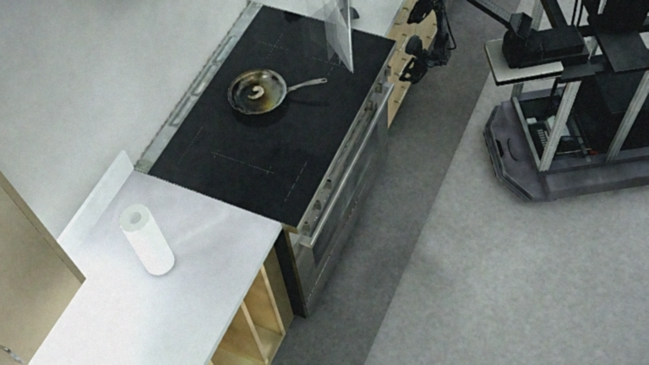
So how much further back is the frying pan at (255, 76) than the paper towel roll at (160, 255), then?
1. 380 centimeters 2. 97 centimeters 3. 192 centimeters 4. 49 centimeters
Answer: 4
So how much further back is the point at (410, 128) than the point at (269, 258), then?
1. 103 centimeters 2. 153 centimeters 3. 337 centimeters 4. 227 centimeters
Answer: 1
So how much further back is the point at (473, 349) than the point at (615, 9), then?
1. 55 centimeters 2. 37 centimeters
Answer: 1
Quick one: depth of the point at (130, 167)?
1. 541 centimeters 2. 370 centimeters 3. 252 centimeters
Answer: 3
What distance is the point at (134, 129) from the camera at?
1. 1143 centimeters 2. 117 centimeters 3. 250 centimeters 4. 535 centimeters
Answer: 3
